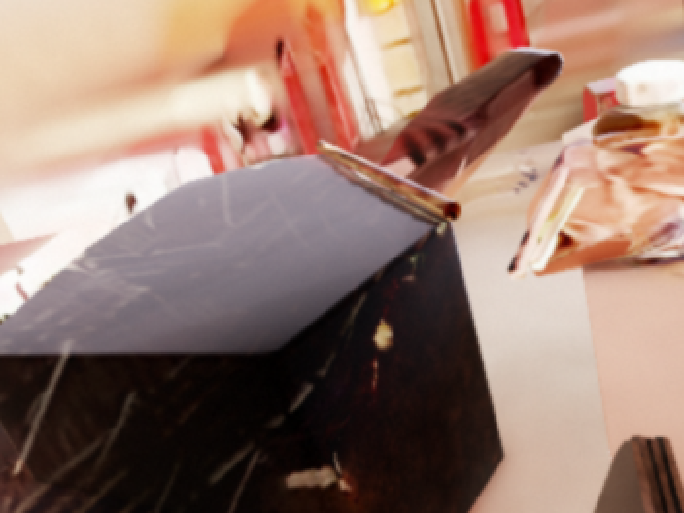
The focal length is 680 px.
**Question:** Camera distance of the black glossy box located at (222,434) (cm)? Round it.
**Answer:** 82

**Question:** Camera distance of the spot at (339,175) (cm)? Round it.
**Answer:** 153

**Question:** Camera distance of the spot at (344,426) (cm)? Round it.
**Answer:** 80

